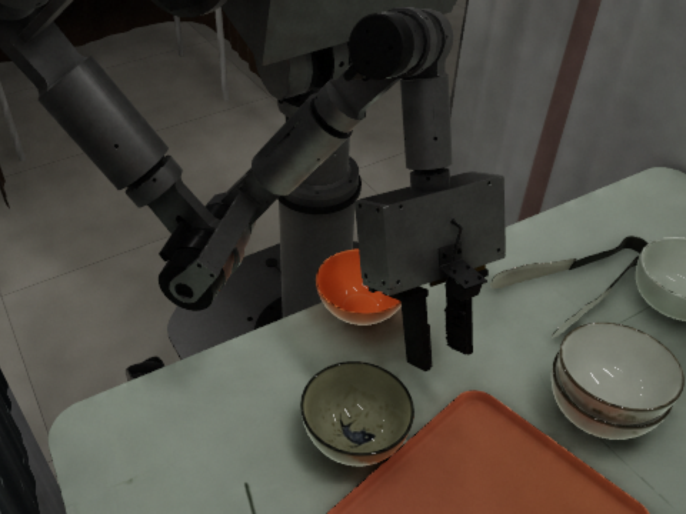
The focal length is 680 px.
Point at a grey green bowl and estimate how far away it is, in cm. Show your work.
Location: (332, 410)
Edge pixels: (317, 372), (395, 451)
Size in pixels = sqrt((395 - 317)^2 + (451 - 372)^2) = 111 px
Physical size: about 11.6 cm
Distance = focal length * physical size / size in pixels = 680 * 11.6 / 111 = 71.1 cm
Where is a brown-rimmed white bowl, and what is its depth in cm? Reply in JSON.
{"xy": [609, 371], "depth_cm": 73.9}
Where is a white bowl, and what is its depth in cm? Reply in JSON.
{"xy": [683, 263], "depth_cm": 87.0}
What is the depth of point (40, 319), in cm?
189.7
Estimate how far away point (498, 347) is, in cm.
81.6
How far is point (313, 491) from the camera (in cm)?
68.9
